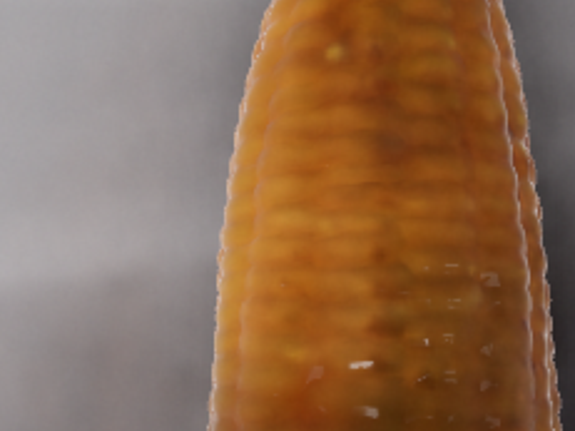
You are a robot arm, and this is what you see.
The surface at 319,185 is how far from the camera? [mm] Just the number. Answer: 123
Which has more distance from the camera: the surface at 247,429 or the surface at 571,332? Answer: surface at 571,332
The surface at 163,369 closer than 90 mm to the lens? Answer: No.
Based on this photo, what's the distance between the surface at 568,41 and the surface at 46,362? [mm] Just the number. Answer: 99
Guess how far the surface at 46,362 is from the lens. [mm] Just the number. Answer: 168
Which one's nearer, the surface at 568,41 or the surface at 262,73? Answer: surface at 262,73
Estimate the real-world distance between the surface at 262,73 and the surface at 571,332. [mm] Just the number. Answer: 65
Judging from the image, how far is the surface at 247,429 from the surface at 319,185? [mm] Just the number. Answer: 30
